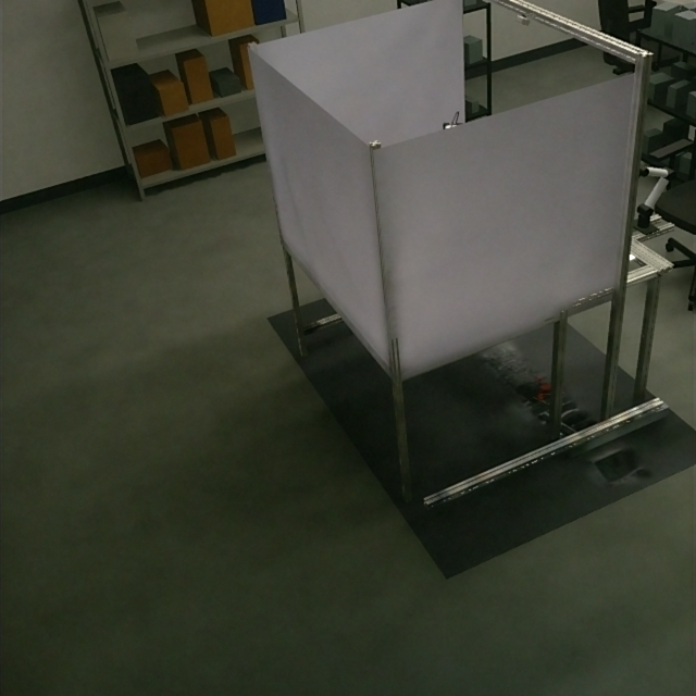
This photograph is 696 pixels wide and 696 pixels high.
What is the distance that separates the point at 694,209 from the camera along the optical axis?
4630mm

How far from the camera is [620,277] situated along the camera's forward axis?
360.8 centimetres

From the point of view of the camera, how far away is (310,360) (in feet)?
15.557

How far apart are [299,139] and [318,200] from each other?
0.252m

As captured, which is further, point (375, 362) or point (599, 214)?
point (375, 362)

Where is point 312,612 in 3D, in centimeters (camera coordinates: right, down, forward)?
(-14.0, 104.8, 348.0)

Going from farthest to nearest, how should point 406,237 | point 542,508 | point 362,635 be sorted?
point 542,508
point 362,635
point 406,237

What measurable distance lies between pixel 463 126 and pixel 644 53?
0.714m

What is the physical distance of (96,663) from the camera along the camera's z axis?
11.160ft

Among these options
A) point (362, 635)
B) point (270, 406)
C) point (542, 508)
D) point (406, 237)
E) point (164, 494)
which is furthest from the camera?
point (270, 406)

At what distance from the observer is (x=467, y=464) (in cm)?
401.5

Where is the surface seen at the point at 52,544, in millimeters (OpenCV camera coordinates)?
(-1312, 872, 3908)

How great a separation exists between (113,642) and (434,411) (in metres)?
1.806

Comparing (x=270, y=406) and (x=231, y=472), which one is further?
(x=270, y=406)

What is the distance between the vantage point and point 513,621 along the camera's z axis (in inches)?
131.98

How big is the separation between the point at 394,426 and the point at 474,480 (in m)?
0.603

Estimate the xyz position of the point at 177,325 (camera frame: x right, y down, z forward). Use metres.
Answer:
(-0.994, -0.130, 5.135)

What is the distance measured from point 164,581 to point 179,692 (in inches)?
20.90

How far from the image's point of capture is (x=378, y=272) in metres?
3.192

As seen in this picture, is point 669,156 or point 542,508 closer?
point 542,508

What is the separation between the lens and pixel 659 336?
4.590 metres

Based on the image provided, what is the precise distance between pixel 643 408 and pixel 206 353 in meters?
2.322

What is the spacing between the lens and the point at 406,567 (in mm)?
3605
